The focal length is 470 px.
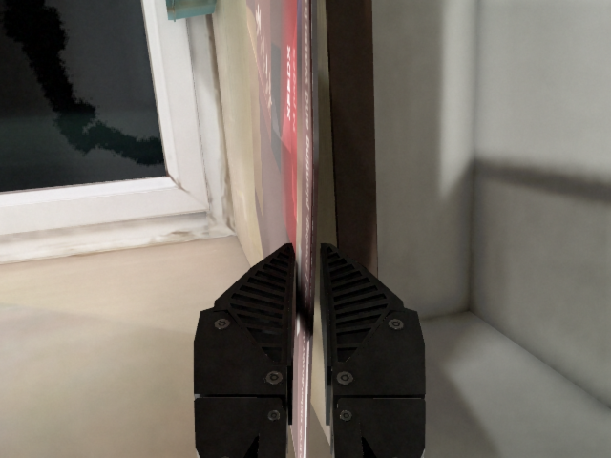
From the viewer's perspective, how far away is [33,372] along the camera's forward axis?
42.0cm

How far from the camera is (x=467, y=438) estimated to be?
0.831ft

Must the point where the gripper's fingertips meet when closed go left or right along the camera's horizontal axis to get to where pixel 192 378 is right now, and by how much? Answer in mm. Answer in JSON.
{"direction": "left", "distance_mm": 97}

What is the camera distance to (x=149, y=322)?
0.505 meters

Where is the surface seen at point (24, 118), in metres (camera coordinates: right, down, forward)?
(-0.425, -0.167, 0.711)

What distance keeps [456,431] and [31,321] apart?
47.0 cm

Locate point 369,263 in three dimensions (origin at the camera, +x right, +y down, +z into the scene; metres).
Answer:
(0.033, 0.018, 0.244)

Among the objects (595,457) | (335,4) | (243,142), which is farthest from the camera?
(243,142)

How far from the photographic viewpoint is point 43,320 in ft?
1.719

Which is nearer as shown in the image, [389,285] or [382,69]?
[382,69]

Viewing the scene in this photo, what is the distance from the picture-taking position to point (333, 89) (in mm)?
216

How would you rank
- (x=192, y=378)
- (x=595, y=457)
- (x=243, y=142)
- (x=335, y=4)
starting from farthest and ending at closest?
1. (x=243, y=142)
2. (x=192, y=378)
3. (x=595, y=457)
4. (x=335, y=4)

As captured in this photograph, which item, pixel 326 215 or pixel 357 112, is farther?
pixel 326 215

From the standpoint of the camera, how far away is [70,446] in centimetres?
32.7

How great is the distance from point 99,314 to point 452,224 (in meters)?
0.396

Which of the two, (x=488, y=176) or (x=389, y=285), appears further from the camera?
(x=389, y=285)

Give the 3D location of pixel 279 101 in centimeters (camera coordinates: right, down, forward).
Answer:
(-1.0, -5.1, 18.6)

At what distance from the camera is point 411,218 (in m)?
0.363

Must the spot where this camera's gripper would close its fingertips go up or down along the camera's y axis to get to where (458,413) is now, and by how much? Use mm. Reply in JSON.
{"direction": "down", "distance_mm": 89}

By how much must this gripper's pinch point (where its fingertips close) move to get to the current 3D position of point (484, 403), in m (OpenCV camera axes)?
(0.106, 0.086, 0.090)

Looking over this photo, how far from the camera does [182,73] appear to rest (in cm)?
72.8

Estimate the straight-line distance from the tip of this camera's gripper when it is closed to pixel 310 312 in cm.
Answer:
3.6

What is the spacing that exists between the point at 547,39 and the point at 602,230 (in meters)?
0.116

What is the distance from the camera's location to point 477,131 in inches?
13.94

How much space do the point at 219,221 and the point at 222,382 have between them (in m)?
0.692

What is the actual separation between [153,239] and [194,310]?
29.9cm

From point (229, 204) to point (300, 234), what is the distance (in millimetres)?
651
